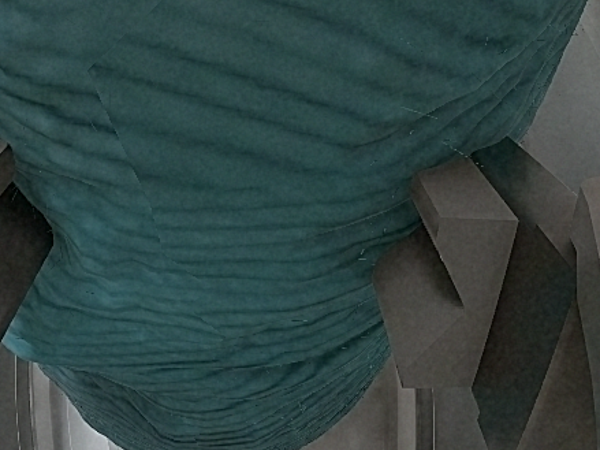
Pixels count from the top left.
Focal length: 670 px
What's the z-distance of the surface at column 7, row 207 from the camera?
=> 7.4 cm
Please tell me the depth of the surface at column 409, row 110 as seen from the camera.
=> 5.7 cm
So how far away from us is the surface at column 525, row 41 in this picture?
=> 6.0 cm
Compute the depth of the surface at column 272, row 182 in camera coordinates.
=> 6.4 cm
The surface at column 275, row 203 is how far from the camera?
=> 6.6 cm
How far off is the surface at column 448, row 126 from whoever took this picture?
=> 6.5 cm
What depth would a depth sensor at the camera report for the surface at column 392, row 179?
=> 6.6 cm
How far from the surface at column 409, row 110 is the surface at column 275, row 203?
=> 1.7 cm
